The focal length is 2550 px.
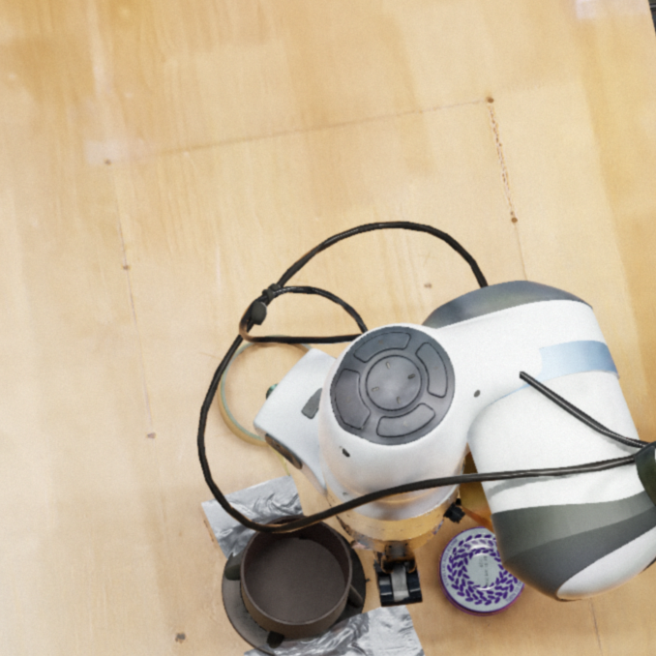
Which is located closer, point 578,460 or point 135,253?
point 578,460

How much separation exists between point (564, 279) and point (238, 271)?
252 mm

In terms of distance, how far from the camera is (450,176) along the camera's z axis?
1.992 metres

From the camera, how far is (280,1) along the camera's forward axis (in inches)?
79.90

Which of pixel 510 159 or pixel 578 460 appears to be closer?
pixel 578 460

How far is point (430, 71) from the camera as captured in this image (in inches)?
79.46

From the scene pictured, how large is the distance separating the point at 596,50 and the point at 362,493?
658mm

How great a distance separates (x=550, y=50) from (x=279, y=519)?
0.460 meters

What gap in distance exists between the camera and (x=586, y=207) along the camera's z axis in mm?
1990

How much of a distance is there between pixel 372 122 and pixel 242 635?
41.9 centimetres

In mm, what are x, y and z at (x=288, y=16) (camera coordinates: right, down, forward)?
(-31, -247, 2026)

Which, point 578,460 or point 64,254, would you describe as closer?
point 578,460

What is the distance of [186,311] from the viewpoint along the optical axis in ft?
6.387

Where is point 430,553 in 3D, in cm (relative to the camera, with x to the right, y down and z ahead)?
(7.6, 16.8, 190.0)

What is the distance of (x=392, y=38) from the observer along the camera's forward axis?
2025mm

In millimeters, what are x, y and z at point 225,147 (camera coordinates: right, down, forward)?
(-80, -141, 1989)

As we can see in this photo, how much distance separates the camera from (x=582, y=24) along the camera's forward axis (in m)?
2.038

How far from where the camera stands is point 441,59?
2.022m

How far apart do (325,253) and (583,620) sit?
0.342 metres

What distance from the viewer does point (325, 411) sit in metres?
1.447

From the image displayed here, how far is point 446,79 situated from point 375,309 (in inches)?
7.89
